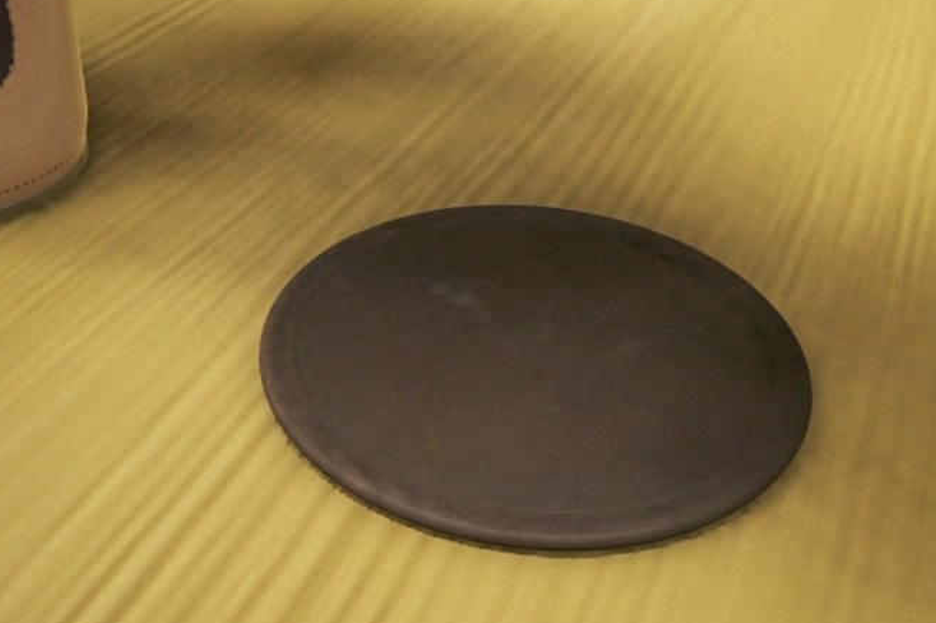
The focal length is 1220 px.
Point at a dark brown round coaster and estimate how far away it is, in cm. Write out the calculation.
Pixel: (395, 381)
Edges: (260, 343), (810, 412)
Apparent span = √((810 - 260)² + (412 - 343)²) = 554 px
Real span ≈ 9.8 cm
Distance = focal length · real span / apparent span = 1220 · 9.8 / 554 = 21.6 cm
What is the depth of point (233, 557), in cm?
18.5
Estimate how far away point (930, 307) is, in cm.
24.3
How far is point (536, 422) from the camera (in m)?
0.21
